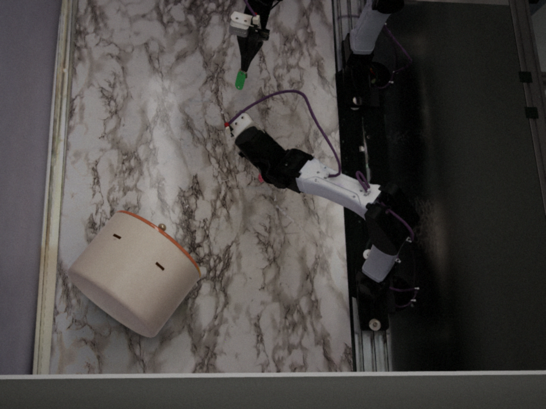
1. How big is the depth gap between the surface at (530, 168) and the cylinder at pixel (139, 299) (feet)? Format: JSON
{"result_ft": 1.6}
2. Camera-to-surface at (305, 248) range (feet)? Format: JSON
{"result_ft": 6.6}
3. Tell me how far into the scene the surface at (208, 73) sits, measured from the camera. Report lengths in feet. Format: JSON
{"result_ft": 7.1}
4. Q: distance between the cylinder at pixel (139, 299) and the surface at (267, 243) (feet)? Format: JSON
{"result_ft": 1.4}
